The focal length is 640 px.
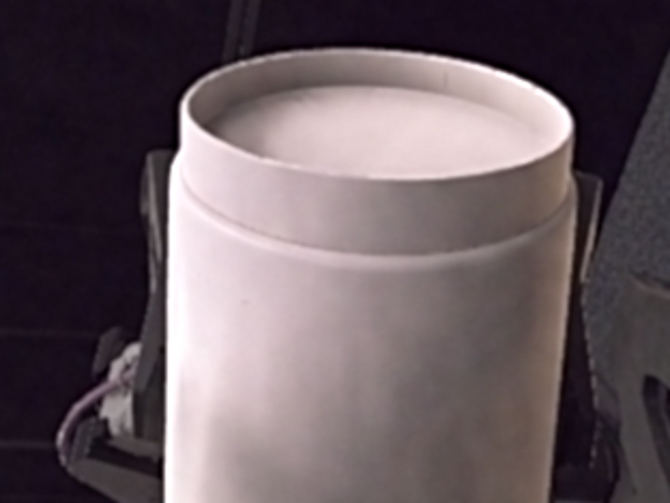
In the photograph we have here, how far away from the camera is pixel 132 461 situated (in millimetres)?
438

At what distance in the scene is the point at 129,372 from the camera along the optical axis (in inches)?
16.52

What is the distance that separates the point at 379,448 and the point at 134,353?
1.248 feet

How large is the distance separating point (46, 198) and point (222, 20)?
578mm

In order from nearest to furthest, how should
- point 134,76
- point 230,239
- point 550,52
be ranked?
point 230,239 → point 134,76 → point 550,52

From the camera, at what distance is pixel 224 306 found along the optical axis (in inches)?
3.44

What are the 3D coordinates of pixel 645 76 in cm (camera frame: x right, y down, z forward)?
(83.3, -47.0, 161.9)

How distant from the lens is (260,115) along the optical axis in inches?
4.32

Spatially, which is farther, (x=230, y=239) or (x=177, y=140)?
(x=177, y=140)

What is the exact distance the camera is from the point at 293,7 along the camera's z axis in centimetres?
139.9

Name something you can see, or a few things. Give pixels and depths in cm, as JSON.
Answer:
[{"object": "white paper cup", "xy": [306, 226], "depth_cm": 7.8}]

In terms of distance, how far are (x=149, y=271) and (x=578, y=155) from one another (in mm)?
1183

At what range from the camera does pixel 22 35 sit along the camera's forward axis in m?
1.379

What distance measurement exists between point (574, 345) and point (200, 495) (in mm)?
76

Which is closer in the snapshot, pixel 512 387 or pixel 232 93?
pixel 512 387

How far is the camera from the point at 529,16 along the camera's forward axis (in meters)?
1.506

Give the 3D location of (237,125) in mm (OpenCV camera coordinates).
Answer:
(-16, -21, 105)

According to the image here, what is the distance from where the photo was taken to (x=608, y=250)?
1801mm
